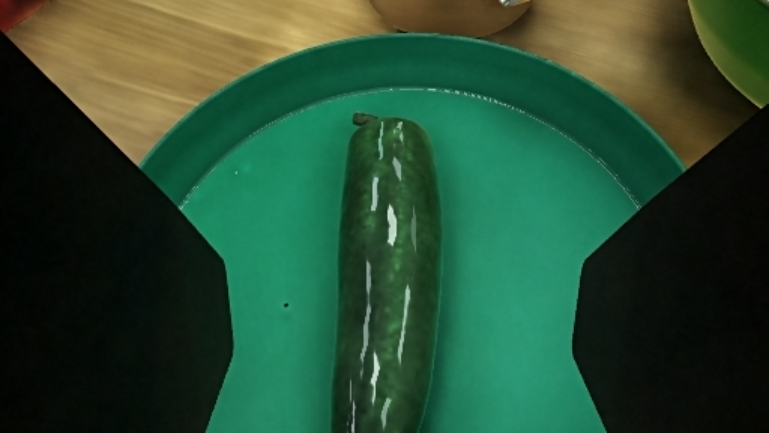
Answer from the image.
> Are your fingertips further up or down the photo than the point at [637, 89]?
down
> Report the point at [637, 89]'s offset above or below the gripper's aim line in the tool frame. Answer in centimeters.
down 1.6 centimeters
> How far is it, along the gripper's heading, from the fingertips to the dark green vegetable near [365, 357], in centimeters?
7.8 centimeters
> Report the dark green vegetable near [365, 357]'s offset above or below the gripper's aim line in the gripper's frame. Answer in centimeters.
down 6.2 centimeters
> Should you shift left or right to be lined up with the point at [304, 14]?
left
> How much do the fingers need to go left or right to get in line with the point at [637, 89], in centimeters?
right 9.3 centimeters
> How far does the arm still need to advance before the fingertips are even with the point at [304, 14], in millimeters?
226 millimeters
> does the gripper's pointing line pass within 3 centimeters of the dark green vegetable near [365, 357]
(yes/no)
no
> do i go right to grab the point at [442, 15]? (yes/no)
yes
